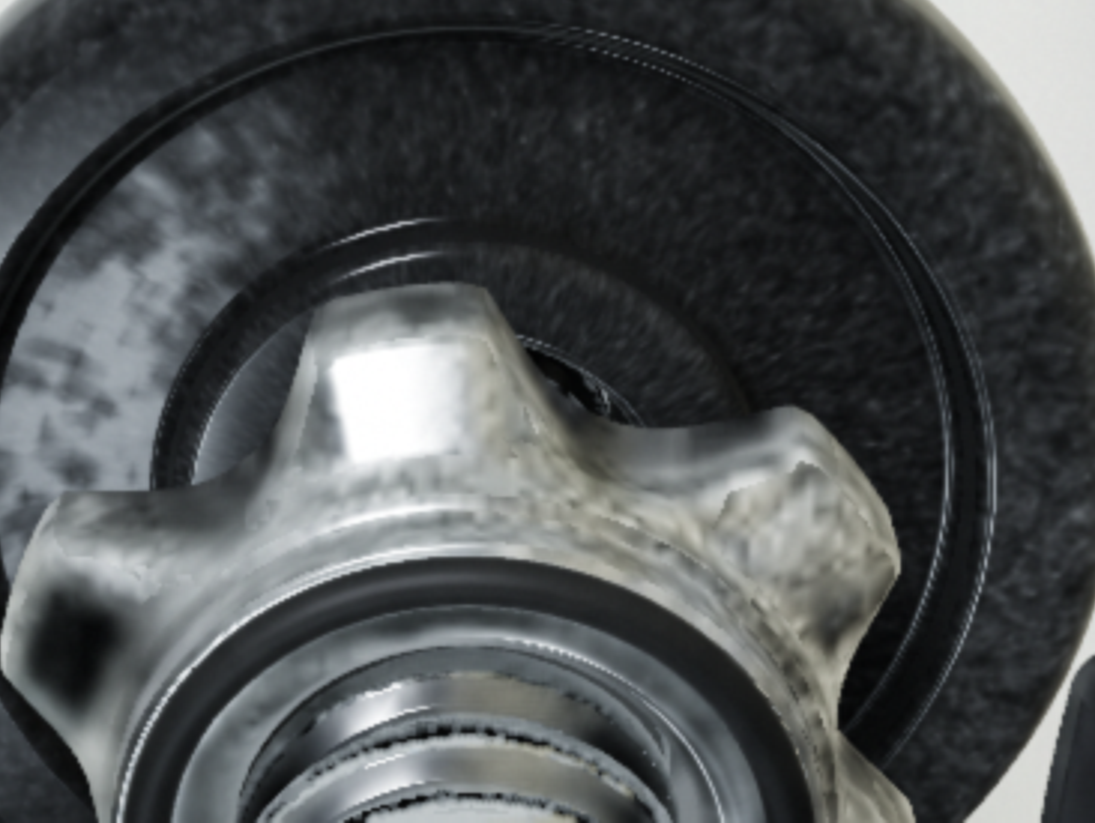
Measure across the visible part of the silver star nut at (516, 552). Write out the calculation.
Real size ≈ 4.8 cm
Edges: (23, 552), (896, 552)
Apparent size = 896 - 23 = 873 px
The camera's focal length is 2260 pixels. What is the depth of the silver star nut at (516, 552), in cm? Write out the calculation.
Distance from the camera = focal length * real size / apparent size = 2260 * 4.8 / 873 = 12.4 cm
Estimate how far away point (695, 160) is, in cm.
15.0
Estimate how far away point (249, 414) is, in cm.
15.5
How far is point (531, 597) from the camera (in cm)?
11.4
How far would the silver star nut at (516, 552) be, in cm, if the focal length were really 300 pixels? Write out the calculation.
Distance from the camera = focal length * real size / apparent size = 300 * 4.8 / 873 = 1.6 cm
